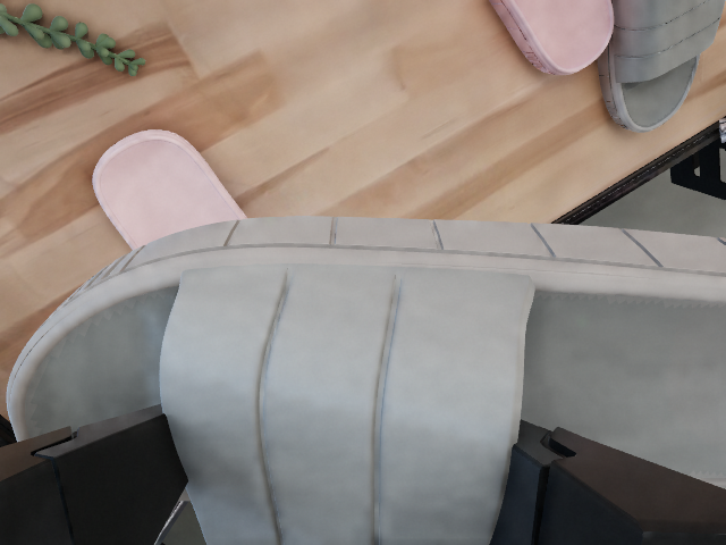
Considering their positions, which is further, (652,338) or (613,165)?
(613,165)

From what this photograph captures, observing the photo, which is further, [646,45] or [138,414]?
[646,45]

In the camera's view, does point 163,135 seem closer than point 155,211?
Yes

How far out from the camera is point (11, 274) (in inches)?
13.87

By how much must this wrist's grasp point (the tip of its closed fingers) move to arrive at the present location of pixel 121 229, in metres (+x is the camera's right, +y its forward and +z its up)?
(-0.161, 0.212, 0.065)

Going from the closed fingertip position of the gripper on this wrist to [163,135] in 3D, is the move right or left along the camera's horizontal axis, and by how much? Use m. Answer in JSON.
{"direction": "left", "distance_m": 0.125}

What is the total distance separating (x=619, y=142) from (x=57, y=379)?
20.61 inches

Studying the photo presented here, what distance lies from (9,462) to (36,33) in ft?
1.05

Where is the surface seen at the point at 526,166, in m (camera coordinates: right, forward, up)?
(0.159, 0.462, 0.103)

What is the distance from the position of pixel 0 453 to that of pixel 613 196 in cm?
55.9

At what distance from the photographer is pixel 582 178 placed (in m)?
0.49

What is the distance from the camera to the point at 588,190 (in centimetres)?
49.8

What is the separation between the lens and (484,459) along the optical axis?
82 millimetres

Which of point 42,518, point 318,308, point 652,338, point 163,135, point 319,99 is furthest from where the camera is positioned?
point 319,99

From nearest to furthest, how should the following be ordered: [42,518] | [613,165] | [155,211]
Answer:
[42,518]
[155,211]
[613,165]

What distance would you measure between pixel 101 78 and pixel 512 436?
35.3cm

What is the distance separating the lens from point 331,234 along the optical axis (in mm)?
115

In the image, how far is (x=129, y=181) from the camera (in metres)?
0.33

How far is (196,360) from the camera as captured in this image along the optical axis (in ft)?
0.31

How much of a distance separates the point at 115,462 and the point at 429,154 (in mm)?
380

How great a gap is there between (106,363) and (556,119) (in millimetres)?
445

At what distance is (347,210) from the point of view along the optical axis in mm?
419

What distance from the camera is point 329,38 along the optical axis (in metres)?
0.36

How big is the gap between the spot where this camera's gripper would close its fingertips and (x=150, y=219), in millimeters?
274

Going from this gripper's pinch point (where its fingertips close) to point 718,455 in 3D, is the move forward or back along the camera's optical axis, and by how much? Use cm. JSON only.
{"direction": "forward", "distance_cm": 2.1}

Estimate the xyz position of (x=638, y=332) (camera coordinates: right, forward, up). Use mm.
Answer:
(67, 117, -15)

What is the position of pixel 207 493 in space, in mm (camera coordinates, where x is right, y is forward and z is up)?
(-37, 112, -52)
